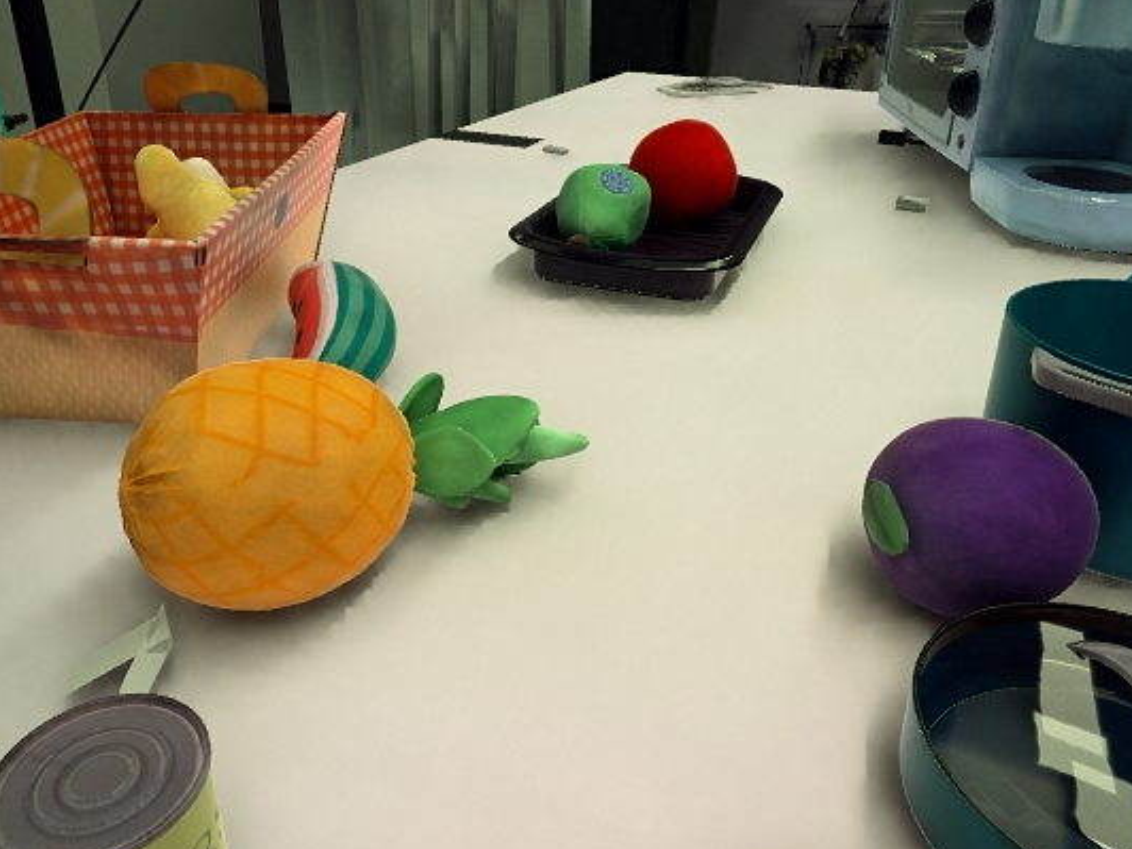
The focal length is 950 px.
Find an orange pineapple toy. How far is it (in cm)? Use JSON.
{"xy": [324, 492], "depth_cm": 29.4}
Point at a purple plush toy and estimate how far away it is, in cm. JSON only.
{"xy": [969, 552], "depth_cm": 29.9}
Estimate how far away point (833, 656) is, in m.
0.313
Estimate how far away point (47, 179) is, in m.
0.387
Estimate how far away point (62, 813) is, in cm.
18.4
